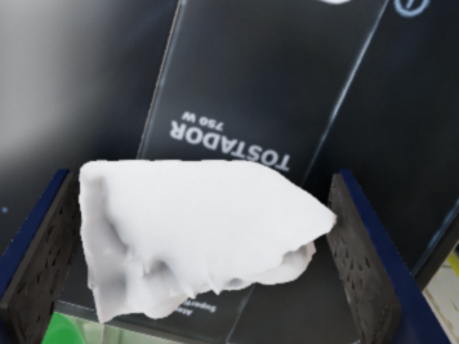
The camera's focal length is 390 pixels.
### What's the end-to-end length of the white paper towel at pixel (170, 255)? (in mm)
Around 75 millimeters

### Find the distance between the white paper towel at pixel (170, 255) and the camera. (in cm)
Around 13.1 centimeters

